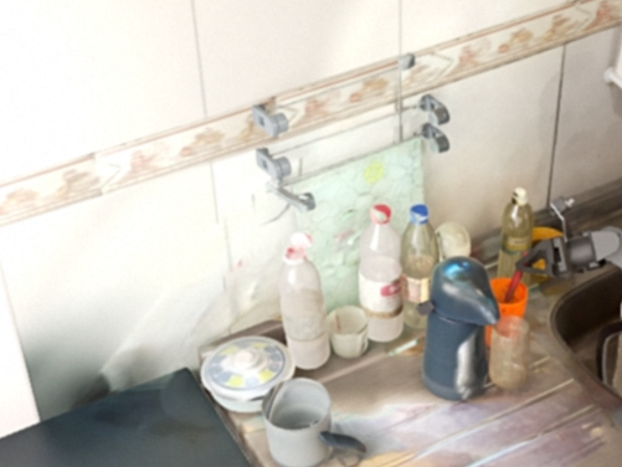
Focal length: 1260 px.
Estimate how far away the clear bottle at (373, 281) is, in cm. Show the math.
True span ≈ 7.7 cm
Edge pixels: (359, 281), (401, 281)
Apparent span = 401 − 359 = 42 px
Depth = focal length × true span / apparent span = 1260 × 7.7 / 42 = 231.0 cm
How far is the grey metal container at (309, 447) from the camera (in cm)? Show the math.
True span ≈ 14.7 cm
Edge pixels: (295, 377), (322, 463)
Apparent span = √((322 − 295)² + (463 − 377)²) = 90 px
Depth = focal length × true span / apparent span = 1260 × 14.7 / 90 = 205.8 cm
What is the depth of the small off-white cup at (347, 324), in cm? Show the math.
True span ≈ 9.5 cm
Edge pixels: (347, 305), (347, 357)
Apparent span = 357 − 305 = 52 px
Depth = focal length × true span / apparent span = 1260 × 9.5 / 52 = 230.2 cm
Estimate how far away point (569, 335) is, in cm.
249.3
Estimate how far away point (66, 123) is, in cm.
183.6
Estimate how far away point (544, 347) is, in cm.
232.5
